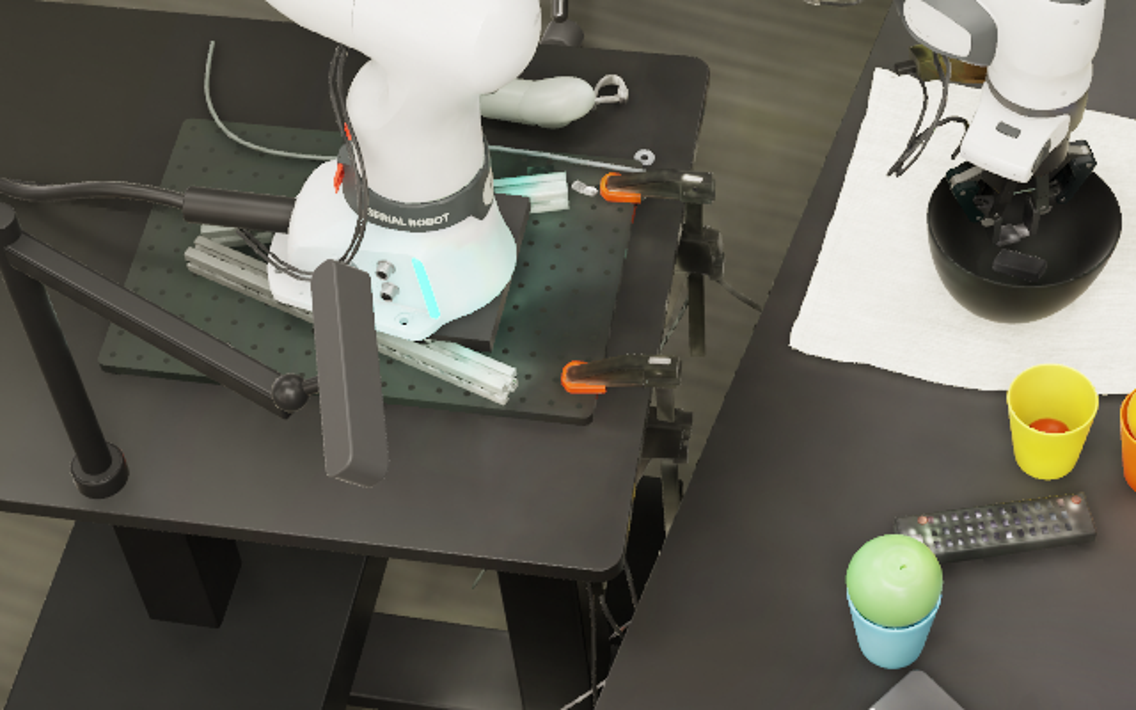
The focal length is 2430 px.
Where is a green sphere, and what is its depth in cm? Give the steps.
Pixel: (890, 599)
Edge pixels: (847, 580), (942, 580)
Span in pixels = 942 − 847 = 95 px
Real span ≈ 7.7 cm
Distance = focal length × real span / span in pixels = 2430 × 7.7 / 95 = 197.0 cm
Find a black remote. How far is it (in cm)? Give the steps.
Pixel: (964, 531)
Edge pixels: (992, 504), (998, 555)
Span in pixels = √((998 − 992)² + (555 − 504)²) = 51 px
Real span ≈ 4.6 cm
Distance = focal length × real span / span in pixels = 2430 × 4.6 / 51 = 219.2 cm
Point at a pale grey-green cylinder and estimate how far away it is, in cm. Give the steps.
Pixel: (563, 94)
Edge pixels: (552, 78), (554, 127)
Span in pixels = √((554 − 552)² + (127 − 78)²) = 49 px
Real span ≈ 4.7 cm
Distance = focal length × real span / span in pixels = 2430 × 4.7 / 49 = 233.1 cm
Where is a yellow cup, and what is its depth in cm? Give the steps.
Pixel: (1053, 400)
Edge pixels: (1052, 364), (1052, 478)
Span in pixels = 478 − 364 = 114 px
Real span ≈ 10.2 cm
Distance = focal length × real span / span in pixels = 2430 × 10.2 / 114 = 217.4 cm
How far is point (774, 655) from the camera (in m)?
2.071
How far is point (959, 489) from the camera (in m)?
2.159
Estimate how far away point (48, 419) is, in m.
2.170
